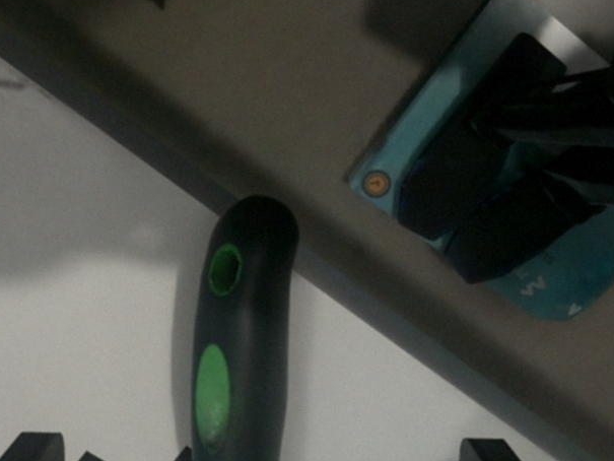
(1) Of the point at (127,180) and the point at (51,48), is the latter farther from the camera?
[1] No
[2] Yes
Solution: [2] Yes
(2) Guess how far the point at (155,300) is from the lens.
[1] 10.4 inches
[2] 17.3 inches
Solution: [1] 10.4 inches
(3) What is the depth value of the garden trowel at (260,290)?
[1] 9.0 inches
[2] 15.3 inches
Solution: [1] 9.0 inches
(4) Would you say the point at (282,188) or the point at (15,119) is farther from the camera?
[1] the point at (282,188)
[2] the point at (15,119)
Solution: [1] the point at (282,188)
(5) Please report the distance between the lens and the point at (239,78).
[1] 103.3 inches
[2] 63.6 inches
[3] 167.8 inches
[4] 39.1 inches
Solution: [4] 39.1 inches
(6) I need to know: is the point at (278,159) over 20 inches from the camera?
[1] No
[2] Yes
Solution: [2] Yes
